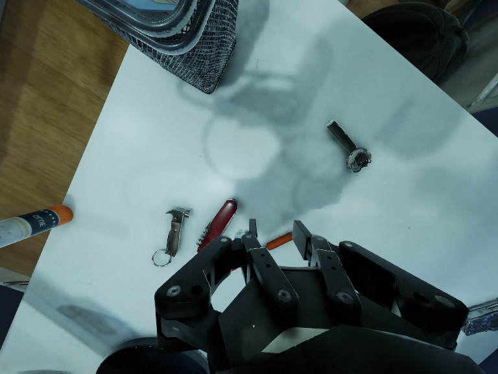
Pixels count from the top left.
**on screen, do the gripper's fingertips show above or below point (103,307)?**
Above

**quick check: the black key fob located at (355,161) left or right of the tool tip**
Right

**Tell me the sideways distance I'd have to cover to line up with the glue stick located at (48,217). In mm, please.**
Left by 272 mm

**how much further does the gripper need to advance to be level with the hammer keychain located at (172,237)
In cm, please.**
3.9 cm

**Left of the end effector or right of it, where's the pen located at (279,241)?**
Right

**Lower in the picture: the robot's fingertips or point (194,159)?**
The robot's fingertips

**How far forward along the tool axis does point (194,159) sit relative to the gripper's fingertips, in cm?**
5.2 cm

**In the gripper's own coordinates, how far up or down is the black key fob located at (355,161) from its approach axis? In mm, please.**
Up by 70 mm

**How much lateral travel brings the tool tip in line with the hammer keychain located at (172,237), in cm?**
Left by 13.2 cm

